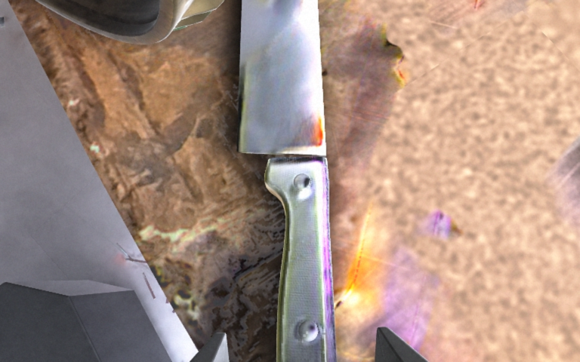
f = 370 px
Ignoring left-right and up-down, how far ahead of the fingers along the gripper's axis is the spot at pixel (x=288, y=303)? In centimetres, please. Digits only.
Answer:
1.0
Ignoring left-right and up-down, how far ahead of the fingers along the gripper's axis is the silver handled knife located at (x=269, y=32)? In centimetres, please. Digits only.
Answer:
7.3
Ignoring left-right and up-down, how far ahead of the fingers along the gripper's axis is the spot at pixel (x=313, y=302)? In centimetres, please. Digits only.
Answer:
1.0
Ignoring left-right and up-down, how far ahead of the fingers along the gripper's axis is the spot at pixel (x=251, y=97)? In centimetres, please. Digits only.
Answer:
5.7
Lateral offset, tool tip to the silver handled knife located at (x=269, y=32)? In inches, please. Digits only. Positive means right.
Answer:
-0.4
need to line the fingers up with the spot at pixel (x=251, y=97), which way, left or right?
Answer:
left
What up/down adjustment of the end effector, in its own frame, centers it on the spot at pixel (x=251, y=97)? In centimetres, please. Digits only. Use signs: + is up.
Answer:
6.4
